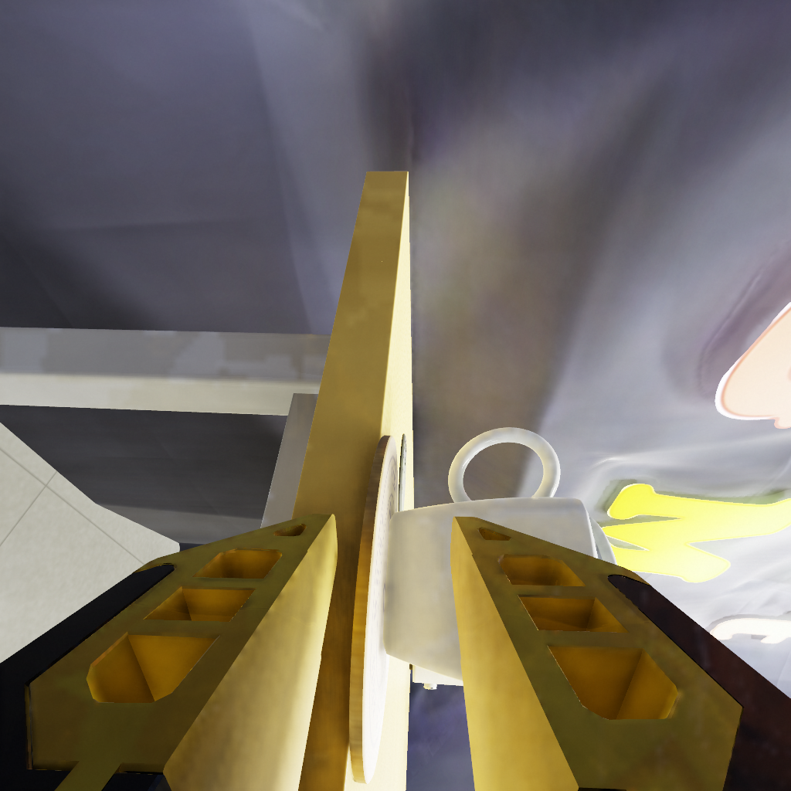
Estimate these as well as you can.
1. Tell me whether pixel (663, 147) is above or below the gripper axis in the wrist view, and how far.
That's 116 mm up, gripper frame.
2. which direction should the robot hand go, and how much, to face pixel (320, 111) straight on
79 mm to the left and 152 mm up.
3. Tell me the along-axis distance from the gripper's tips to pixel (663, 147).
Estimated 305 mm.
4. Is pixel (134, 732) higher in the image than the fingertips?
No.
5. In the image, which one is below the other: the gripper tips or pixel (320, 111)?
In the image, the gripper tips are below pixel (320, 111).
